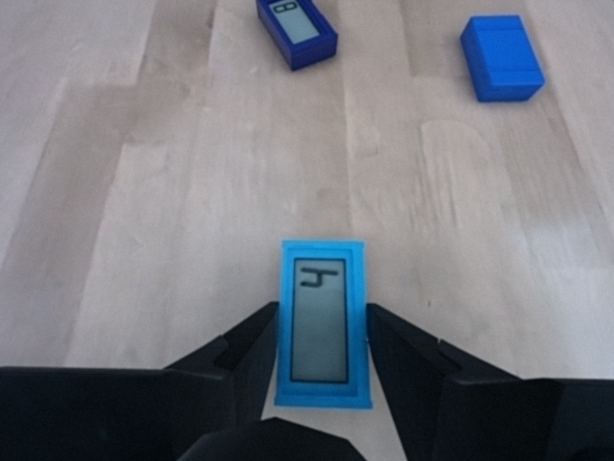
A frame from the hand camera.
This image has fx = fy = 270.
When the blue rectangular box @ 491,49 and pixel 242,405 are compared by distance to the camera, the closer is pixel 242,405.
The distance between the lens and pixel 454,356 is 6.2 cm.
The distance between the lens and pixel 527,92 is 17.4 cm.
